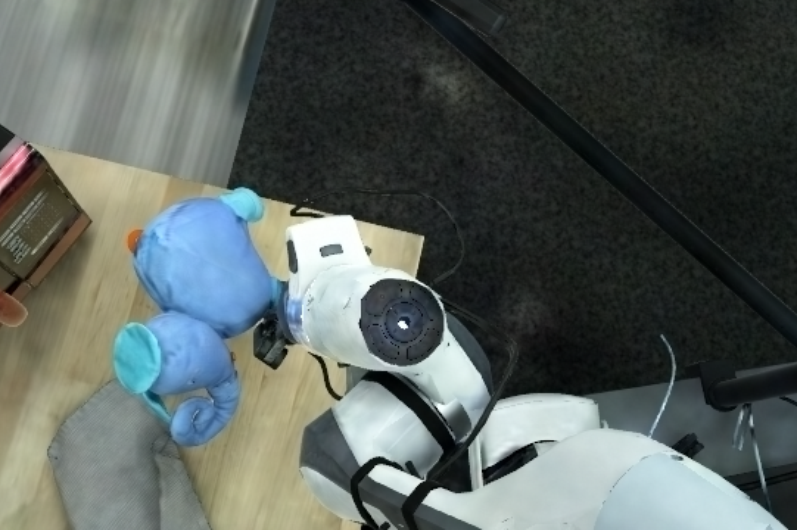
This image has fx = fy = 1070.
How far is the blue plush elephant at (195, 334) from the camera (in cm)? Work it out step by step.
True span ≈ 25.8 cm
Edge pixels: (181, 446), (213, 197)
Span in pixels = √((213 - 181)² + (446 - 197)²) = 251 px
Distance from the camera = focal length · true span / span in pixels = 1070 · 25.8 / 251 = 110.0 cm
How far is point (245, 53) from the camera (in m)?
2.271
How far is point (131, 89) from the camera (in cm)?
221.7
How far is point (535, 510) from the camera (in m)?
0.733
